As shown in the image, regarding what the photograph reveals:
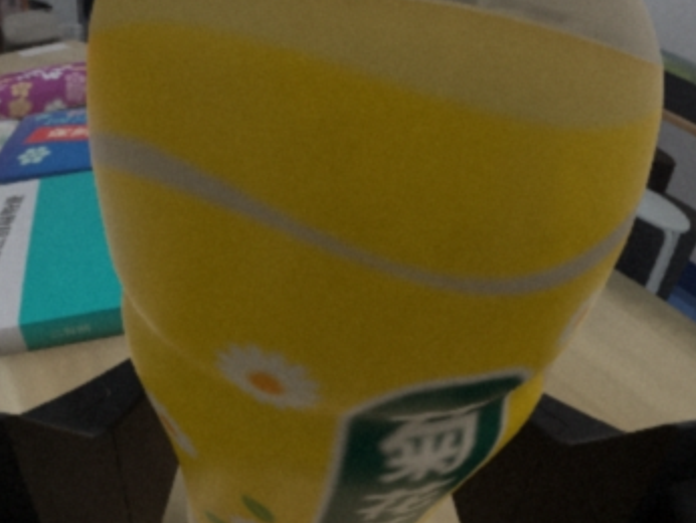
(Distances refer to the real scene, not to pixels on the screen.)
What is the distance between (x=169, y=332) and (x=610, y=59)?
4.1 cm

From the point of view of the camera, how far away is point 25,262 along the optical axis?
0.25 m

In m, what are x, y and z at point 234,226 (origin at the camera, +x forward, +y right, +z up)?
(0.030, -0.007, 0.002)

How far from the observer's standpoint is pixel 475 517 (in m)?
0.08

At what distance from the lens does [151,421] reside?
7.1 centimetres

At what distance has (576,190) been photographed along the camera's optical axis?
29 millimetres

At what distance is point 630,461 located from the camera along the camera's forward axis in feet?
0.16

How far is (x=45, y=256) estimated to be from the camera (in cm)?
25.7

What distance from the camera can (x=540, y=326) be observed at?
37 millimetres

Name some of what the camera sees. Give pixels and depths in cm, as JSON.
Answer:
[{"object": "yellow tea bottle", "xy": [439, 188], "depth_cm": 2.7}]

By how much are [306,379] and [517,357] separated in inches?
0.69

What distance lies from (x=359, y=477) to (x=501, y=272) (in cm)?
2.6

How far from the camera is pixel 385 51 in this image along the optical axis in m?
0.02

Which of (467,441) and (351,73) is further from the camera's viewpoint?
(467,441)

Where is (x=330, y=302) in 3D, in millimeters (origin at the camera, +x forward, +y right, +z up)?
(32, -1, -3)

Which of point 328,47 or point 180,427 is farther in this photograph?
point 180,427
